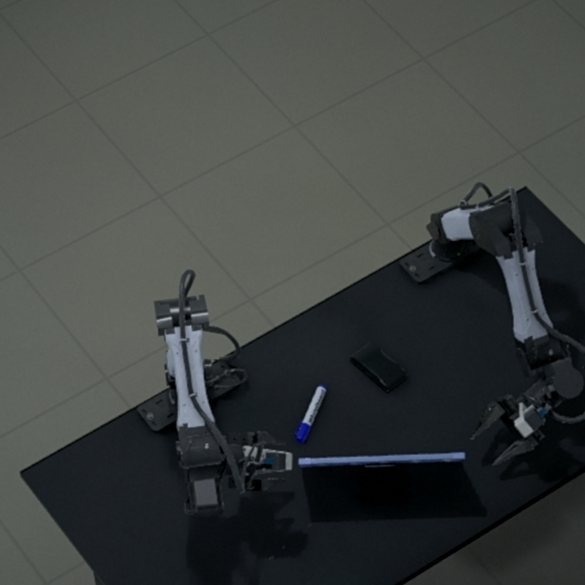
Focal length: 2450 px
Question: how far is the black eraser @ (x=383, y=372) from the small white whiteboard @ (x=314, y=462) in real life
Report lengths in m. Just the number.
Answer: 0.37

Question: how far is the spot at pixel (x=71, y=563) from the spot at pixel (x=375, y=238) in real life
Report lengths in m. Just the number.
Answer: 1.14

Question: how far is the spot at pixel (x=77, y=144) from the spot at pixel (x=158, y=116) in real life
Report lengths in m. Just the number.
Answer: 0.22

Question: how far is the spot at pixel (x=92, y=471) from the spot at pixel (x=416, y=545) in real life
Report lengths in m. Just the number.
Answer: 0.63

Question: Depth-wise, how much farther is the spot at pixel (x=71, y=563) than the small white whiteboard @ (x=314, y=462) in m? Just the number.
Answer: 0.97

